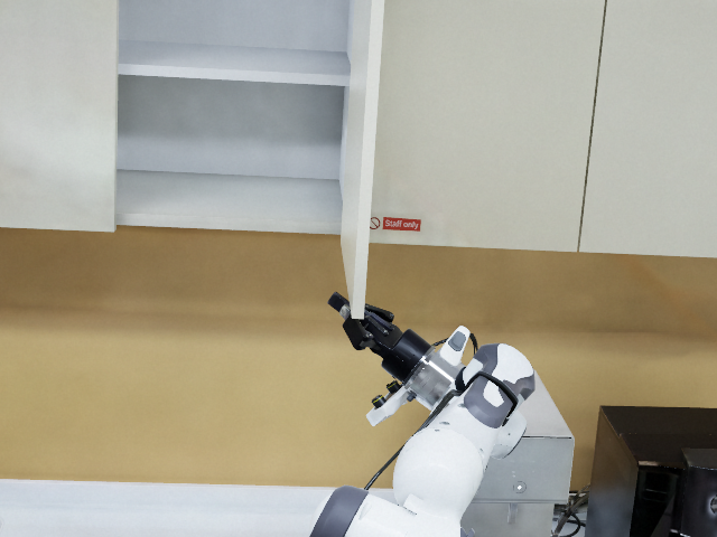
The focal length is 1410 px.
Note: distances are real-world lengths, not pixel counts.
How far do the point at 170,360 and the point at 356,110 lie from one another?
0.890 m

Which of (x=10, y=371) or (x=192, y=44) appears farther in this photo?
(x=10, y=371)

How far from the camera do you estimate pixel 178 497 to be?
2935 mm

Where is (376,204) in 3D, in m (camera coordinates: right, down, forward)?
(0.032, -0.113, 2.467)

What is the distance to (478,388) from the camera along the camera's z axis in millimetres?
1877

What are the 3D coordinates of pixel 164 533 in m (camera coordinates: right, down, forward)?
(-0.390, 0.532, 2.835)

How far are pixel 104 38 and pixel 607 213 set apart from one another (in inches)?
36.33

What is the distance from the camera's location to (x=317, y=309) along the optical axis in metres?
2.848

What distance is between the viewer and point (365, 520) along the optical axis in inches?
65.49

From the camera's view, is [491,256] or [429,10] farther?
[491,256]

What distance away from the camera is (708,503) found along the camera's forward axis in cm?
248.1

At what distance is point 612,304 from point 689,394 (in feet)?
0.881

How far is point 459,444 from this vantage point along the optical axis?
1756mm

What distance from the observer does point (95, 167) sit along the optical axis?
2.419 meters

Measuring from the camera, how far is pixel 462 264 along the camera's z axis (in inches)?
111.68

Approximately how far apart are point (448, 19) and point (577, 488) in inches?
44.65
